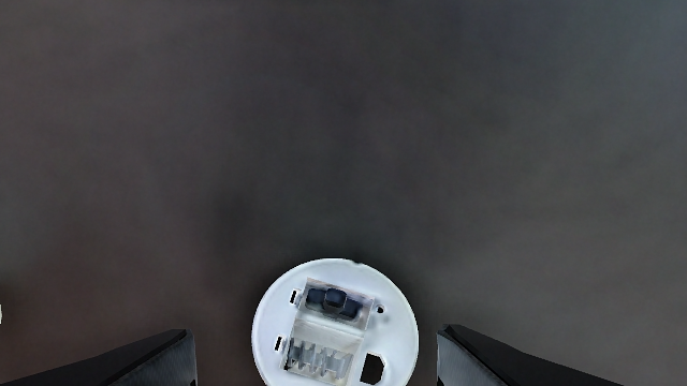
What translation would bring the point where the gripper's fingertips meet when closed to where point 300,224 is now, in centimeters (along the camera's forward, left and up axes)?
(0.6, 0.4, 2.8)

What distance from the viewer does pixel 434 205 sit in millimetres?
157

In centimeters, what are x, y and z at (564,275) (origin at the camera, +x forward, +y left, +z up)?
(16.5, -4.7, -1.8)

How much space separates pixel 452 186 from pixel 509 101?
21 mm

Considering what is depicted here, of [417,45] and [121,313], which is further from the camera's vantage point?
[121,313]

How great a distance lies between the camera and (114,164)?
0.154 m

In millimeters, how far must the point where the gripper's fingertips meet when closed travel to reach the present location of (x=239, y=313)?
26

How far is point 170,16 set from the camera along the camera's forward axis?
0.458 feet

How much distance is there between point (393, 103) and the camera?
14.7 cm

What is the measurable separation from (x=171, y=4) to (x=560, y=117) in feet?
0.247

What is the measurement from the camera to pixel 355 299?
16.3 cm

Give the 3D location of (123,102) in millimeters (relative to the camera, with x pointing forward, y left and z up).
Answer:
(148, 42, 17)

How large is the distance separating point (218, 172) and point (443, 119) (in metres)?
0.046

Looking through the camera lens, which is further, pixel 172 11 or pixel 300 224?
pixel 300 224

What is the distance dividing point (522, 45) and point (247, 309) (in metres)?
0.081

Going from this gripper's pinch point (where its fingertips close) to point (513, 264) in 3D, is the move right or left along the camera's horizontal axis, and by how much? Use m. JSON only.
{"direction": "right", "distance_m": 0.041}

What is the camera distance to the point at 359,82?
0.476 feet

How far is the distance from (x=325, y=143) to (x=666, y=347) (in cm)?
9.1

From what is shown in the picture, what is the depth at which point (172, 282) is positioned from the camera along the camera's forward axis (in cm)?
16.8

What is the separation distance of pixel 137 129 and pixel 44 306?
5.0 cm

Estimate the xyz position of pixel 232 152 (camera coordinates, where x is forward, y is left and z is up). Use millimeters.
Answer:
(153, 22, 8)

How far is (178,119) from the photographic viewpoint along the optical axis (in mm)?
149

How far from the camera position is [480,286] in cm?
16.7

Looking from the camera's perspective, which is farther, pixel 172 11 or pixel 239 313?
pixel 239 313
